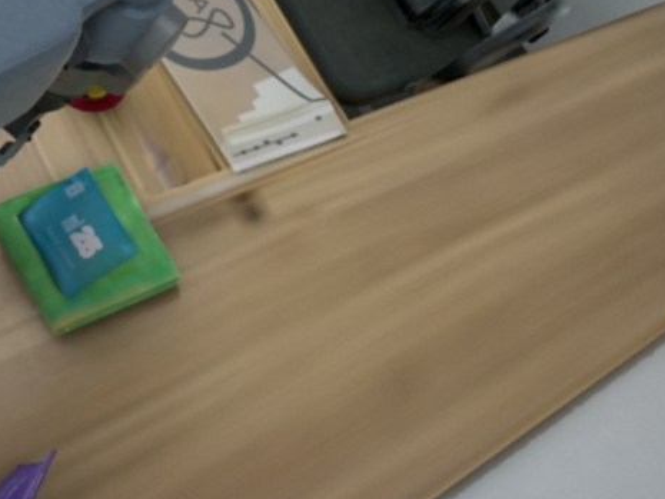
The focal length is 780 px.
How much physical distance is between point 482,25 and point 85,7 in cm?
136.3

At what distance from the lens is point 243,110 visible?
997mm

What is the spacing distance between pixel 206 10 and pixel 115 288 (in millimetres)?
425

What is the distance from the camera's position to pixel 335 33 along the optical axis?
1.548 metres

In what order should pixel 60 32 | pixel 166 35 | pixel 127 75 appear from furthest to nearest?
1. pixel 127 75
2. pixel 166 35
3. pixel 60 32

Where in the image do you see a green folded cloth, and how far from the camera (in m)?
(86, 305), 0.807 m

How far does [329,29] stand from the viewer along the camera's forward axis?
1547mm

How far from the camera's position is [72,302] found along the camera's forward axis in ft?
2.632

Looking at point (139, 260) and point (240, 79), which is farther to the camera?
point (240, 79)

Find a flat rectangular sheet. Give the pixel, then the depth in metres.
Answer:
[248,66], 1.026 metres

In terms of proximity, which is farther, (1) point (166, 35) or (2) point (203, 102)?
(2) point (203, 102)

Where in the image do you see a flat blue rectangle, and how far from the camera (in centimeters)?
(95, 238), 83.0 centimeters

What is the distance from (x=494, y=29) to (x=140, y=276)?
1.103m

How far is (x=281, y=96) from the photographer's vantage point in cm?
102.6

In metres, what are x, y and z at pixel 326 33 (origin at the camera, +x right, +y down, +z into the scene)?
(-0.011, -0.431, 1.540)

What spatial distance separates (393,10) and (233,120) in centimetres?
77.3

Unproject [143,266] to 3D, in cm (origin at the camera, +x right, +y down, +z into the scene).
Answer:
(-20.6, 1.9, 84.3)

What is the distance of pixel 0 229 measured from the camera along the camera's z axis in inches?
31.61

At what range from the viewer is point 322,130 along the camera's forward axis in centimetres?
102.9

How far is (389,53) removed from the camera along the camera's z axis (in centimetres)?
158.2
